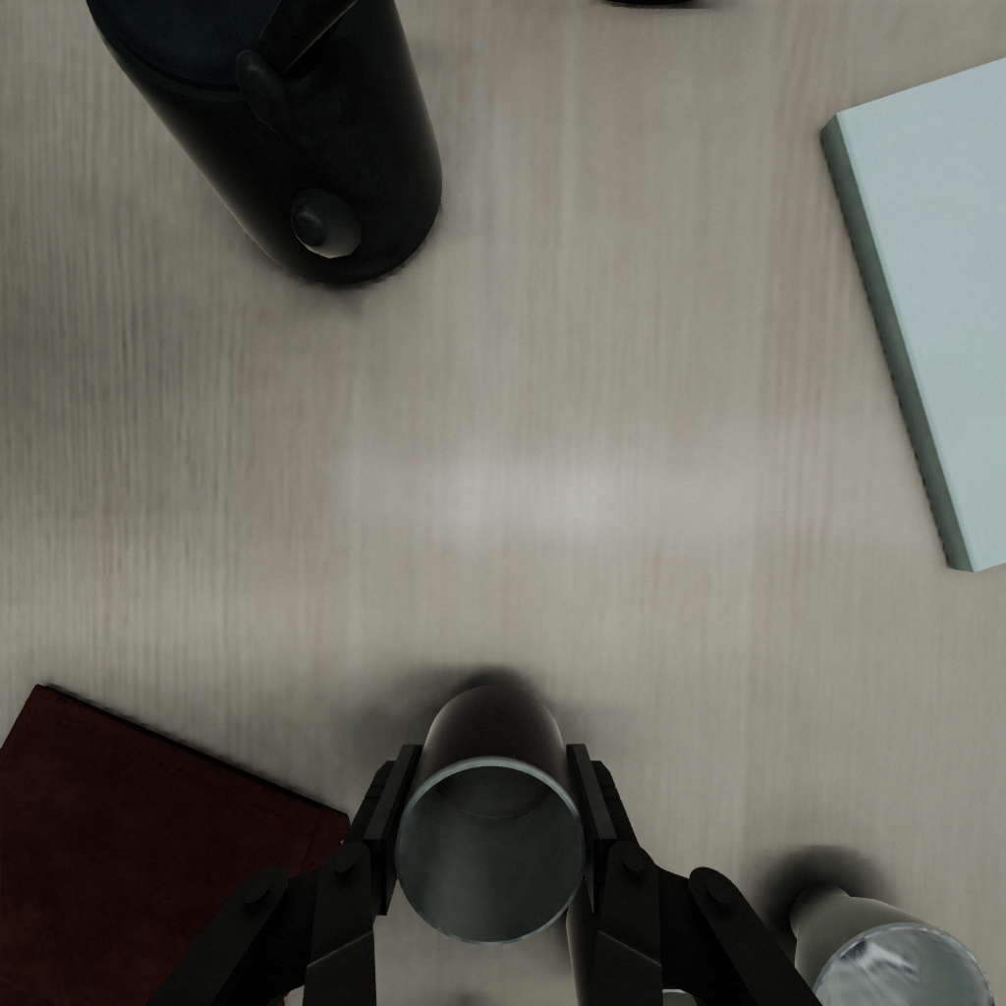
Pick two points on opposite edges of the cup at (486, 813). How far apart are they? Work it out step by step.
Physical size: about 5.7 cm
Edges: (409, 788), (586, 847)
Size in the image = sqrt((586 - 409)^2 + (847 - 788)^2) = 187 px
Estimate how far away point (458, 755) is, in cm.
9.8
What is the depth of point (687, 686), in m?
0.15
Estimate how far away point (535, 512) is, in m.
0.15
